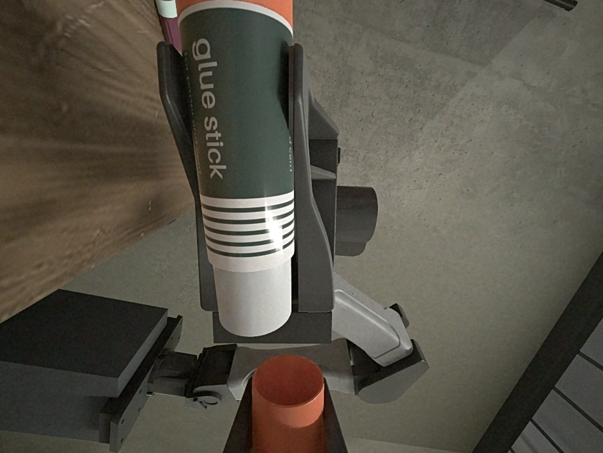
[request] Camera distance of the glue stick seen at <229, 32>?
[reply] 44 millimeters
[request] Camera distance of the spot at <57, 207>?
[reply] 155 millimeters
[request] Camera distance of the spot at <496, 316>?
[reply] 1066 millimeters
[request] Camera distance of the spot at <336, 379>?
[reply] 357 millimeters
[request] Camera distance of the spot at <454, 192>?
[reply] 879 millimeters
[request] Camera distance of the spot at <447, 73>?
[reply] 756 millimeters
